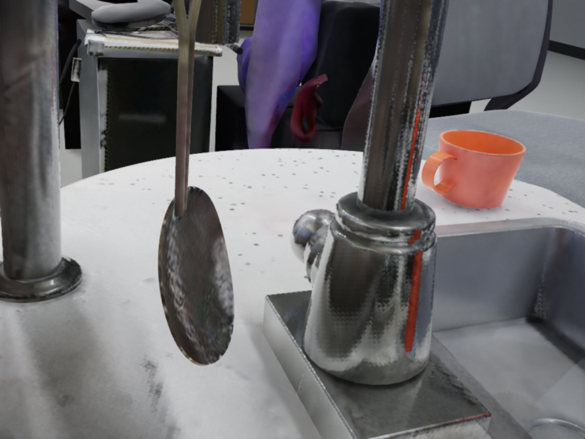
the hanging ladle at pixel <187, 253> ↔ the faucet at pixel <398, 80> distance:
9 centimeters
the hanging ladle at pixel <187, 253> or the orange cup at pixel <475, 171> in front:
the hanging ladle
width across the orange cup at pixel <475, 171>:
6 centimeters
